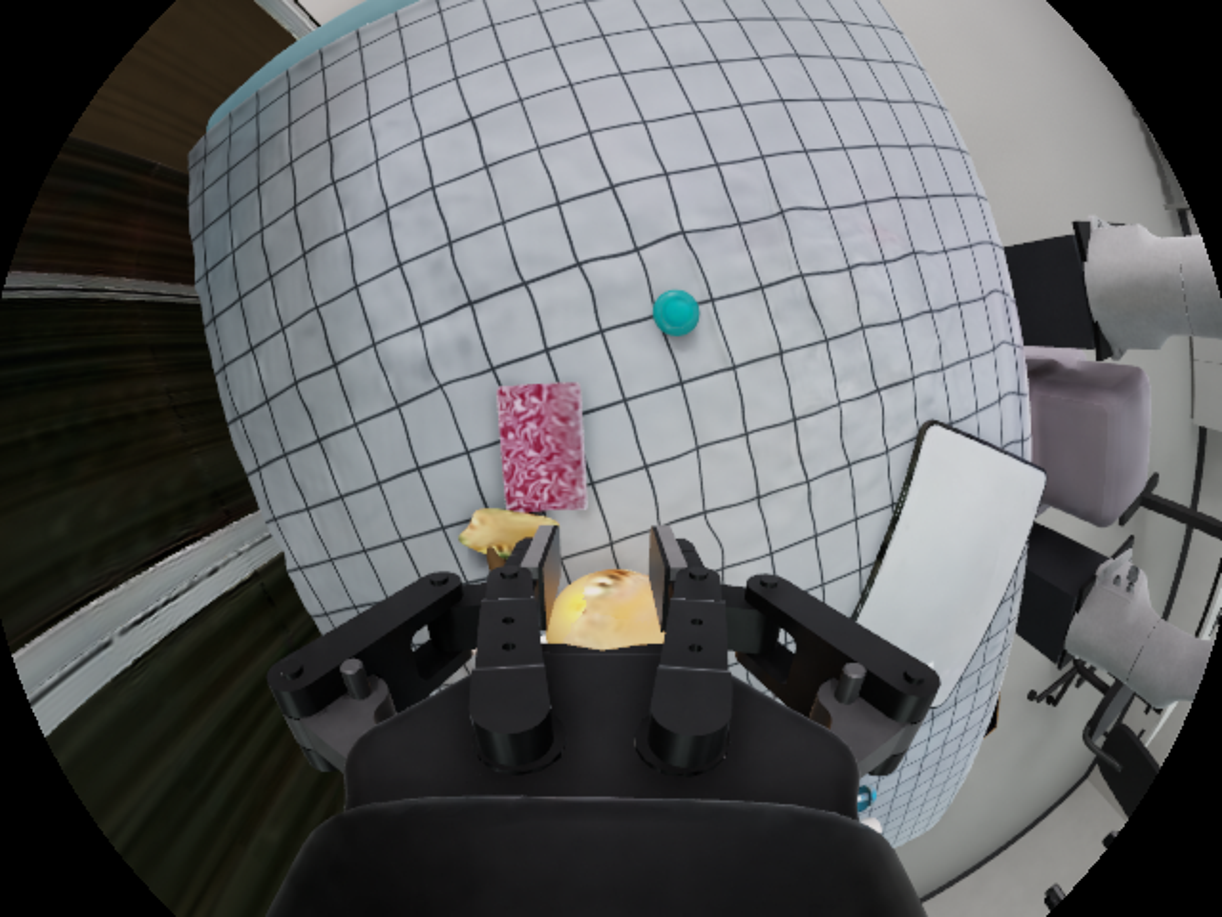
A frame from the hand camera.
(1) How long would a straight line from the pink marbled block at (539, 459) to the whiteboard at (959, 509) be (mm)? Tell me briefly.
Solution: Around 363 mm, point to point.
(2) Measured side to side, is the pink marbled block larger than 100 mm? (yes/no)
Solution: No
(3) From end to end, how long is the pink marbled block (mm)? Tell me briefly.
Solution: Maybe 86 mm.
